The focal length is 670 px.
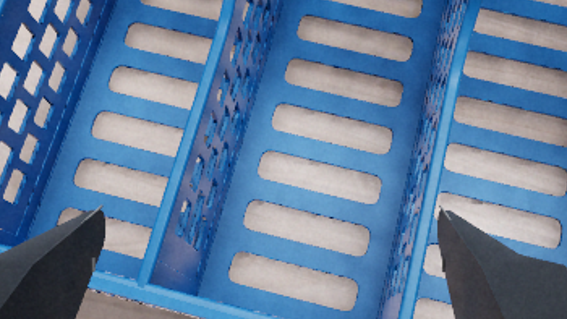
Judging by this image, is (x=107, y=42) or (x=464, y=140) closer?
(x=464, y=140)

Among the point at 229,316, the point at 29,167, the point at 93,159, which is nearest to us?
the point at 229,316

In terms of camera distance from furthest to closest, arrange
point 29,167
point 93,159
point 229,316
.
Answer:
point 93,159, point 29,167, point 229,316

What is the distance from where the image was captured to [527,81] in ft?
1.048

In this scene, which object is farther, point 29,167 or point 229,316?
point 29,167

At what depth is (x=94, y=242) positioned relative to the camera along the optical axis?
0.417 ft

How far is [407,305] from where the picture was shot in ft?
0.675

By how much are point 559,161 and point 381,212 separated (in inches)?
3.38

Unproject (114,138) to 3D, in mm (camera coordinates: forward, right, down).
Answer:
(321, -80, -10)

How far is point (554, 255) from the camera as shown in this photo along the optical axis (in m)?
0.292

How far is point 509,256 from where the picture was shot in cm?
10.0

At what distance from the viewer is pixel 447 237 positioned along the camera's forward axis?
121 millimetres

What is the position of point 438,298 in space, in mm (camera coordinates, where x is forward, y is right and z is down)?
(289, 67, 60)

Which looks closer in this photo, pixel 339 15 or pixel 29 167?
pixel 29 167

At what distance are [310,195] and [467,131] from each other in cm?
7.9

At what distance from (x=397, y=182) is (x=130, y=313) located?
0.132 meters

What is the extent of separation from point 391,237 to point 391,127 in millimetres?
52

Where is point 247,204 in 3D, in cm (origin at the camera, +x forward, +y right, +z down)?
(30.4, -1.6, 2.0)

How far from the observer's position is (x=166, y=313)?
0.297m

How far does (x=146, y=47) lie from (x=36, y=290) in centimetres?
24.8

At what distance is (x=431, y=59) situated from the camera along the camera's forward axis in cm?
32.0

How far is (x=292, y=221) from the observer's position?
306 mm

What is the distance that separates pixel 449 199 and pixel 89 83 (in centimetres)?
17.9
